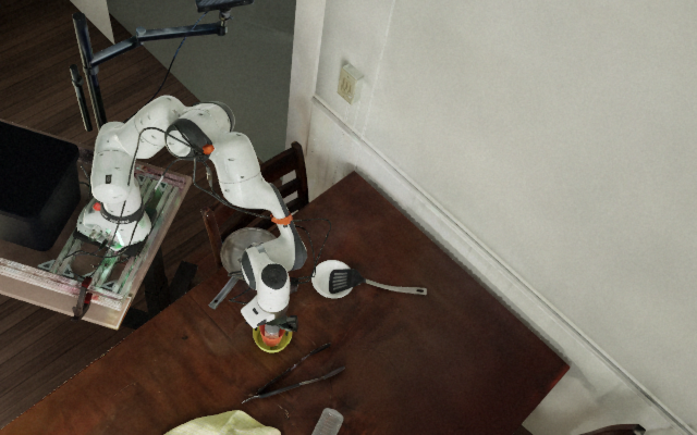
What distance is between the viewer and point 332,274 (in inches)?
92.14

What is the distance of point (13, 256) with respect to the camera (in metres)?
2.23

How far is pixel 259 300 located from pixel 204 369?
351 mm

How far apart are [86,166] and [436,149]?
1182 mm

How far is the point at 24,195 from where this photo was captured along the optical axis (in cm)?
207.6

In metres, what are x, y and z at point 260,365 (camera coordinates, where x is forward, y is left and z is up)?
(2.157, 0.263, -0.445)

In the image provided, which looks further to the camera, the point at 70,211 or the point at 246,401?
the point at 70,211

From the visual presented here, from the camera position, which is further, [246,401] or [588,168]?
[246,401]

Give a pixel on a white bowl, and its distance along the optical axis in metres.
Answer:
(319,285), 2.318 metres

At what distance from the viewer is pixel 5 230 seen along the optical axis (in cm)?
217.6

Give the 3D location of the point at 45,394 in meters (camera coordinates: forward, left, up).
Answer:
(2.774, 1.169, -0.682)

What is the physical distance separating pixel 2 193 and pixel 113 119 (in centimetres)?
152.2

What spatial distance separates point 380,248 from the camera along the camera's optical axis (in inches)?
95.57

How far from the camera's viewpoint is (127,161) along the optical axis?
1969mm

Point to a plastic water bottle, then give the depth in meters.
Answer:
(329, 415), 2.035 meters

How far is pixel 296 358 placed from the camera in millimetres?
2183

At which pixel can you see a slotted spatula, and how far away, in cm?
(355, 275), 229.9 cm

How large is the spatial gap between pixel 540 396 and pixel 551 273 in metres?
0.39

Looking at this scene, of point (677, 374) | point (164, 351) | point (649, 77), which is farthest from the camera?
point (164, 351)

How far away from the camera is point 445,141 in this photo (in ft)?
7.09
